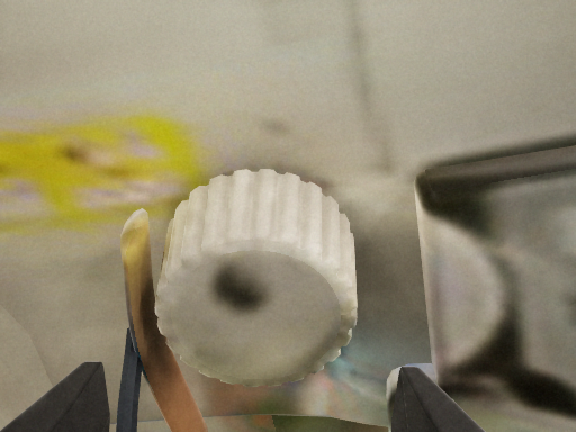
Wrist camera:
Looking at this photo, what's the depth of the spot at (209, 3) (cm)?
Its depth is about 12.4 centimetres.
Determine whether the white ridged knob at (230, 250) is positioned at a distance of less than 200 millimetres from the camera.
yes
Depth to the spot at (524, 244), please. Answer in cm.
13.5 centimetres, roughly.
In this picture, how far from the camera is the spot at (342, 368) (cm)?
17.1 centimetres from the camera.
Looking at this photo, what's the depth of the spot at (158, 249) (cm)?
Estimated at 15.2 centimetres.
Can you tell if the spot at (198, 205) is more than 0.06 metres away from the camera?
yes
